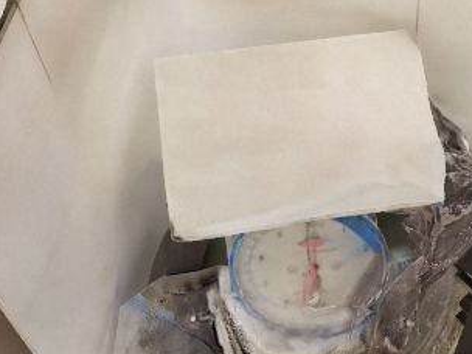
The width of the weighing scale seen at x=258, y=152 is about 1 foot.
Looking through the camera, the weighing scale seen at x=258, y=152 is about 4 feet away.
